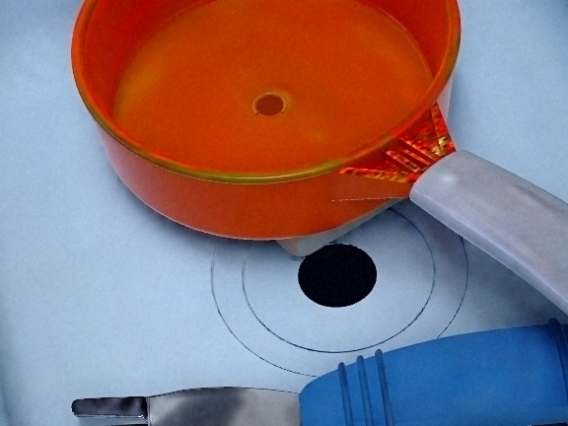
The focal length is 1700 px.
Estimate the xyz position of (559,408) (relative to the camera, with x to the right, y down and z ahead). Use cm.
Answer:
(5.7, 4.0, 35.0)

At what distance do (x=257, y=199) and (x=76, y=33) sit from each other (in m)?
0.064

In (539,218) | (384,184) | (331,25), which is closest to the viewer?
(539,218)

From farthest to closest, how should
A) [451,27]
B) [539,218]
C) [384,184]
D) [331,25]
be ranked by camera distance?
[331,25] → [451,27] → [384,184] → [539,218]

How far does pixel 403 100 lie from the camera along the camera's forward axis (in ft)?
1.353

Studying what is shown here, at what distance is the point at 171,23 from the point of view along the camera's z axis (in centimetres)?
43.4

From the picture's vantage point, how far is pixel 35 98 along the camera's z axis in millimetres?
440

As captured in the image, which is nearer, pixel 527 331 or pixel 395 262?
pixel 527 331

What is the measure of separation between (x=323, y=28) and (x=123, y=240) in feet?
0.249

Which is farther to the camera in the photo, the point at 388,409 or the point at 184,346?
the point at 184,346

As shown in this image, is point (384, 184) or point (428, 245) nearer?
point (384, 184)

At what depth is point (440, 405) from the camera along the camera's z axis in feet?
1.147

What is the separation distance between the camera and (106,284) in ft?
1.308

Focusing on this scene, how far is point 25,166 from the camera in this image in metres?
0.425

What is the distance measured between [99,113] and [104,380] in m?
0.060

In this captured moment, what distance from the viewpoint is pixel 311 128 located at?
0.409 metres

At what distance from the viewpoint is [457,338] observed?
1.175ft

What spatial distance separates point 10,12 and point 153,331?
0.104m

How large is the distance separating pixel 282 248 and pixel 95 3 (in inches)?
2.91

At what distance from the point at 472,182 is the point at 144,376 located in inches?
3.43

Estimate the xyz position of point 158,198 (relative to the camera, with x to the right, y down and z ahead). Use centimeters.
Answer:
(-2.9, -0.3, 38.8)

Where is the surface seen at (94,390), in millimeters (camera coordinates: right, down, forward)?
(-43, 40, 379)

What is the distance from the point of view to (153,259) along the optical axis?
0.402m
